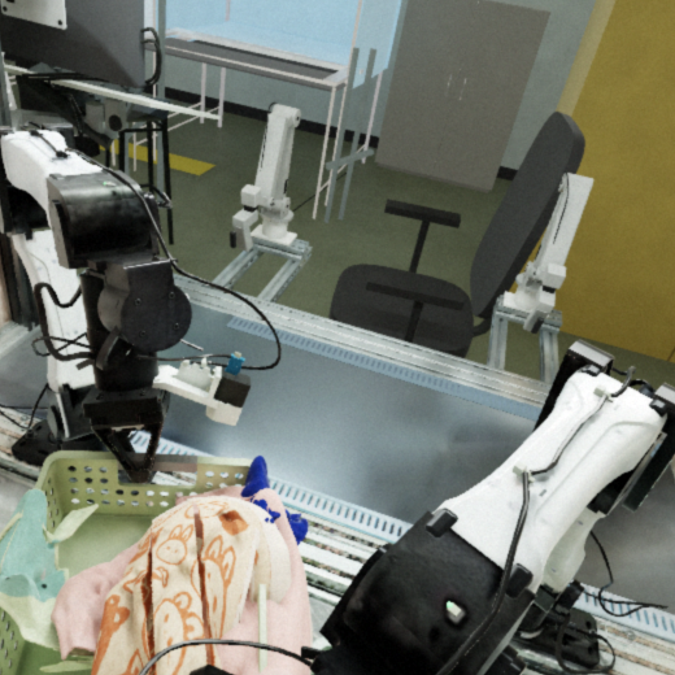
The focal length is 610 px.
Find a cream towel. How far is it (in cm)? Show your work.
Pixel: (138, 604)
Edge pixels: (98, 633), (276, 524)
Span in pixels = sqrt((276 - 98)^2 + (633 - 524)^2) = 209 px
True span: about 16.6 cm
Depth = focal length * true span / span in pixels = 610 * 16.6 / 209 = 48.4 cm
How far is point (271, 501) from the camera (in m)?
0.563
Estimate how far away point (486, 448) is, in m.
1.009
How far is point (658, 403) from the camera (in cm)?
39.4
